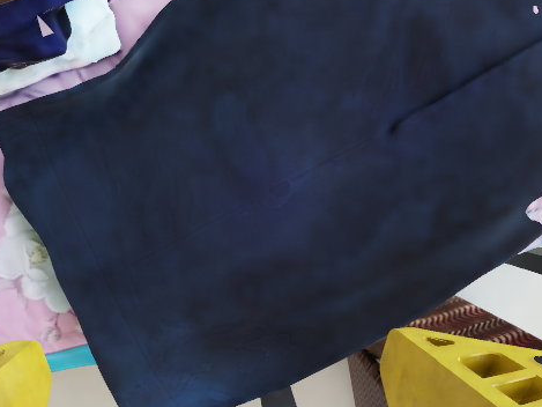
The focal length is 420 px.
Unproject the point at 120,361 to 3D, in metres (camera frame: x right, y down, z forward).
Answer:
(-0.129, 0.137, 0.326)

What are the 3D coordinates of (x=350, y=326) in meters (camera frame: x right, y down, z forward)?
(0.081, 0.120, 0.396)

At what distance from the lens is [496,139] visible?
14.46 inches

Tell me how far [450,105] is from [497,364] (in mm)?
328

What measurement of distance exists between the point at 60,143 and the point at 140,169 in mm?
72

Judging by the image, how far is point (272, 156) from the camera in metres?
0.343

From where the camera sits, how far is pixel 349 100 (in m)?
0.350

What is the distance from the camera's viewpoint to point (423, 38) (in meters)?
0.357

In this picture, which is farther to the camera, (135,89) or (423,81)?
(423,81)

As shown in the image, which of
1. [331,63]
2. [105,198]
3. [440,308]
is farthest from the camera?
[440,308]

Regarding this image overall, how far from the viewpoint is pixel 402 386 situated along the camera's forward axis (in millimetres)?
85

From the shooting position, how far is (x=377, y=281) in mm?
379

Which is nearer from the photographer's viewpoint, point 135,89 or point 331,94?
point 135,89

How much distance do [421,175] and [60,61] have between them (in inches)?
12.89

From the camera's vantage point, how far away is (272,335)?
0.374 meters

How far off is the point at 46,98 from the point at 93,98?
0.039 meters

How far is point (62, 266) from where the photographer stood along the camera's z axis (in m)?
0.307

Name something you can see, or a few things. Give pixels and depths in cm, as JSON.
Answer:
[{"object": "dark trousers", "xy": [421, 133], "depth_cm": 35.4}]
